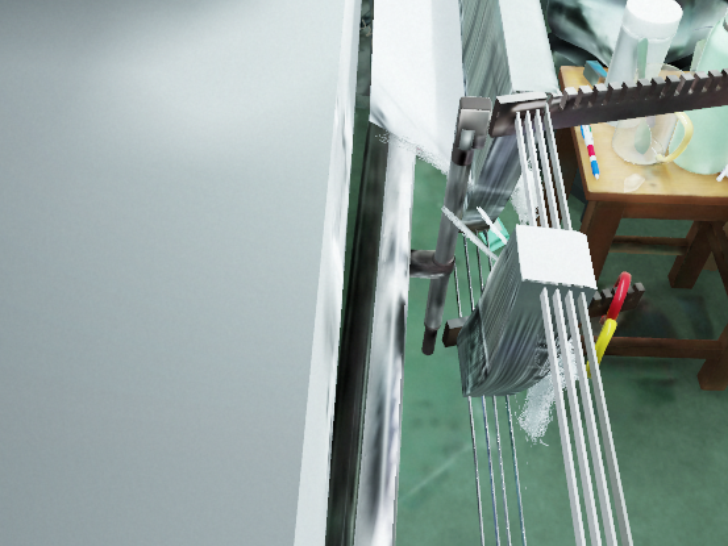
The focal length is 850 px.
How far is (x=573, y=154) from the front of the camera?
136.3cm

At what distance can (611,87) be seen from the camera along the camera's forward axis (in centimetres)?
54.8

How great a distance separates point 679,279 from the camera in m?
1.599

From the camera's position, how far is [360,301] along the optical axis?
1.480m

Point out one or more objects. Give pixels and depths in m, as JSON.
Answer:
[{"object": "clear mug", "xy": [648, 142], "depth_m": 1.103}, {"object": "brown slotted comb plate", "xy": [723, 84], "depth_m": 0.574}]

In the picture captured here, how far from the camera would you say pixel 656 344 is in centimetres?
139.1

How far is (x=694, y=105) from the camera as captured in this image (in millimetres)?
583
